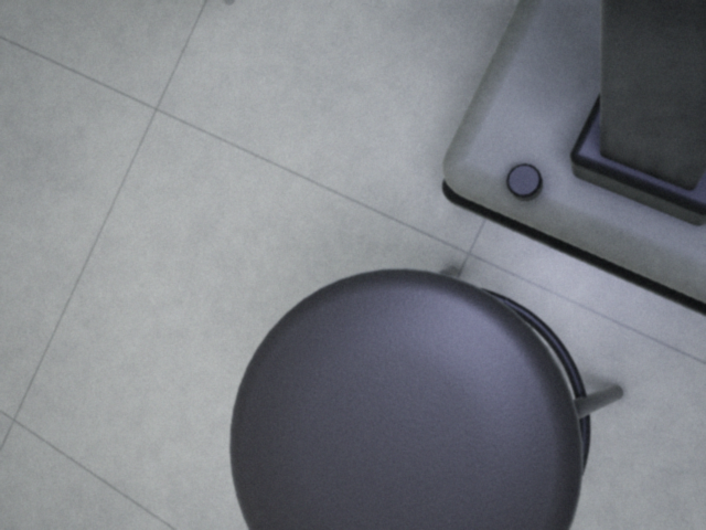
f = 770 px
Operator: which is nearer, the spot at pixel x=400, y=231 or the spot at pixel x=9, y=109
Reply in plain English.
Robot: Closer: the spot at pixel x=400, y=231
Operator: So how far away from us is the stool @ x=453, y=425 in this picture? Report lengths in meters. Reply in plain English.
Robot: That's 0.65 meters.
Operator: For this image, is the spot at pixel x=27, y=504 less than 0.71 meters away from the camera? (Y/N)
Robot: N.
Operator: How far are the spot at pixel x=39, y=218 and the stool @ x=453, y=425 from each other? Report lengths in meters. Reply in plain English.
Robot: approx 1.00 meters
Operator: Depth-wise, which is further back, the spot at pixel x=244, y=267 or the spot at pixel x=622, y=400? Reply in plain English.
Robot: That would be the spot at pixel x=244, y=267.
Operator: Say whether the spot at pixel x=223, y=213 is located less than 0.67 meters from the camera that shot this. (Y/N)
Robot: N.
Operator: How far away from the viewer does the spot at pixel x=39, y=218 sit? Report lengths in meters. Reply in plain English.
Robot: Estimated at 1.37 meters.
